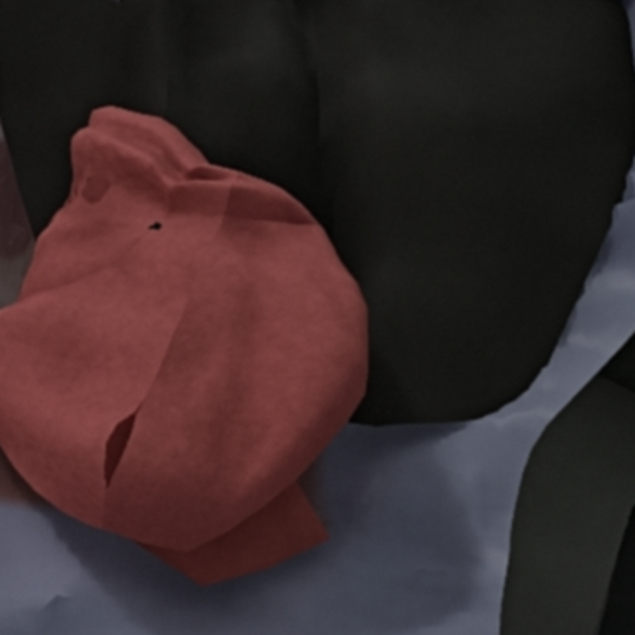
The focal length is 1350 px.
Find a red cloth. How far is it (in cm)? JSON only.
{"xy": [210, 313], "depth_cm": 33.7}
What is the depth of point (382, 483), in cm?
37.8
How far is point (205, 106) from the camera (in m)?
0.386
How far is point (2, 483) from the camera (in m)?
0.356
